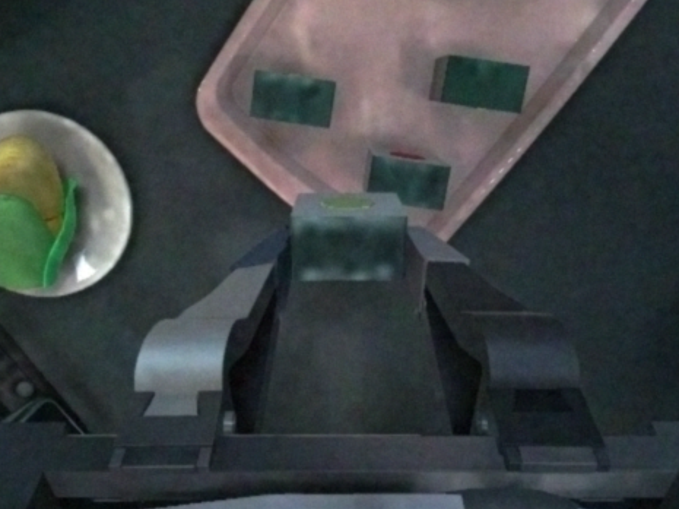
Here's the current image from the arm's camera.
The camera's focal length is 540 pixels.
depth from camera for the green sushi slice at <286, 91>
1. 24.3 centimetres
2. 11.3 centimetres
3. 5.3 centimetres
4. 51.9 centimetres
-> 1
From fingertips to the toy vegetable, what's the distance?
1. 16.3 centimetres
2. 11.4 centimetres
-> 1
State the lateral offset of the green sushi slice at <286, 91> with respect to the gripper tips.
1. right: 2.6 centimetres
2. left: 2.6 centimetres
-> 2
